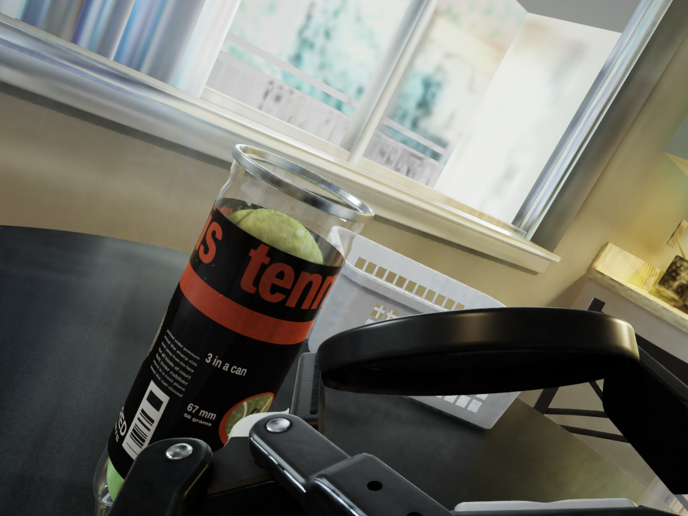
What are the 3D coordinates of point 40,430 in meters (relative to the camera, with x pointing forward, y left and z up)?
(0.353, 0.188, -0.107)

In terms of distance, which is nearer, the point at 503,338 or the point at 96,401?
the point at 503,338

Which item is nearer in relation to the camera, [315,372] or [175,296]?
[315,372]

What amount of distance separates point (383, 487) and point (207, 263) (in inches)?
7.63

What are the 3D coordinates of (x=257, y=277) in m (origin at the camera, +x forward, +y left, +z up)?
(0.258, 0.039, -0.009)

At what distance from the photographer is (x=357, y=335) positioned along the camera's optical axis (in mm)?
129

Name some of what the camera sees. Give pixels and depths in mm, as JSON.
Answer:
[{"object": "black round lid", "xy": [498, 352], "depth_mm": 159}]

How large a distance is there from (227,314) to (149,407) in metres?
0.066

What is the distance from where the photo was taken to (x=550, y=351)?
0.520 feet

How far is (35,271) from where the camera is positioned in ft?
1.729

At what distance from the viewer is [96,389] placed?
41.5cm

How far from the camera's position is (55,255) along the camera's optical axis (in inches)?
22.69

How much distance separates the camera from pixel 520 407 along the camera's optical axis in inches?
32.41

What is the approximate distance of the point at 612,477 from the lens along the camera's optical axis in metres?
0.739

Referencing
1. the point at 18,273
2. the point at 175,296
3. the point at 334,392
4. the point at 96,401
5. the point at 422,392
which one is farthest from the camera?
the point at 334,392

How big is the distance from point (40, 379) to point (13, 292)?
12.0 cm

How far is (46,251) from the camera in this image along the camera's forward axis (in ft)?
1.884

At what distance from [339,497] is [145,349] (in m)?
0.445
